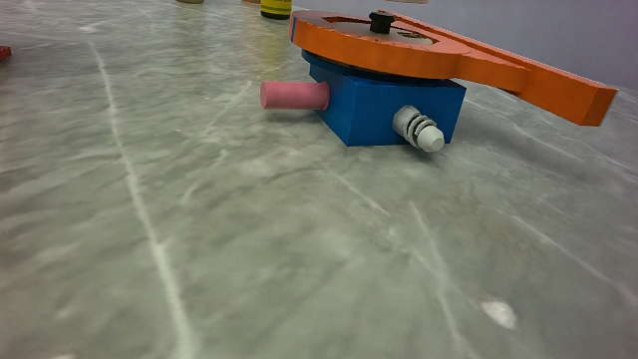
how long is the thing, the pin located at (x=303, y=90)
(in inches) Number only.

1.3

Set the gripper width for the bolt: how wide is it? (in inches) Number only.

0.6

Does the pin located at (x=303, y=90) surpass 1.3 in in width?

No.

